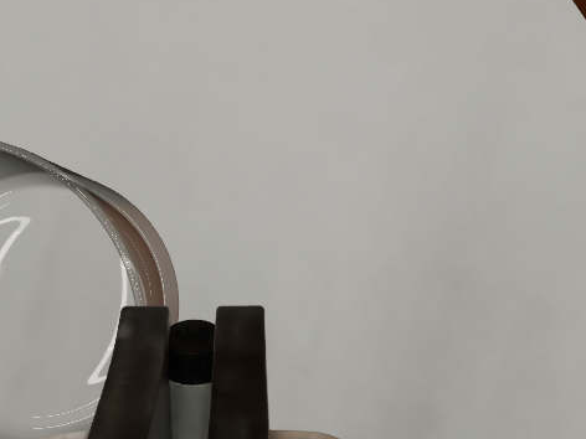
The point at (401, 78) and the point at (256, 243): distance?
Options: 0.07 m | 0.04 m
0.07 m
Let me know whether the point at (256, 243) is farther from the camera than 0.1 m.
Options: No | Yes
Yes
Find the distance between the point at (545, 89) and the camera.
Options: 0.66 m | 0.27 m | 1.03 m | 0.42 m
0.27 m
Report the depth value at the point at (546, 39).
Options: 0.08 m | 0.15 m | 0.27 m | 0.05 m
0.27 m
What depth does the camera see the point at (235, 197) at?
Options: 0.26 m | 0.13 m
0.26 m
